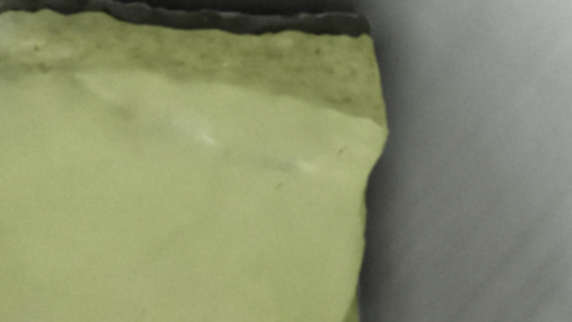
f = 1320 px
### Depth to the yellow sponge seen at 56,282, please.
13.4 cm

### Depth to the surface at 224,130, please.
12.7 cm

### Depth to the surface at 85,290, please.
13.5 cm

### Depth to the surface at 349,182, please.
13.0 cm

### Depth to the surface at 349,165, please.
12.9 cm

### Depth to the surface at 67,65, please.
12.4 cm

